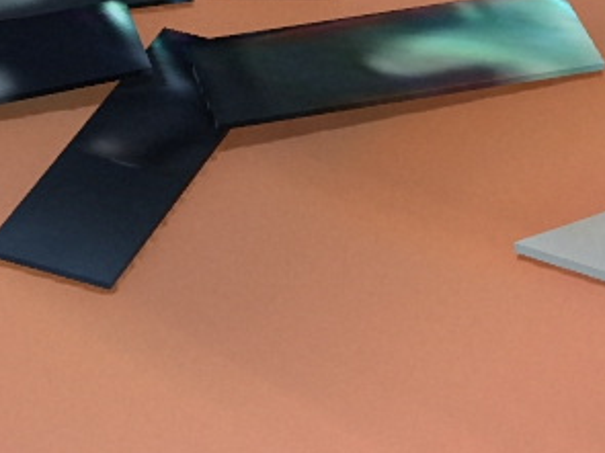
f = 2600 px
The estimated depth of the black rectangular slab seen at <284, 60> from the camera is 16.3in.
From the viewpoint of this photo, the point at <115, 89> is 16.3in away.
Seen from the camera, the point at <538, 11> lies at a depth of 16.8in.
Measured point to point, the point at <105, 189> and the black rectangular slab seen at <284, 60> are 1.6in apart.
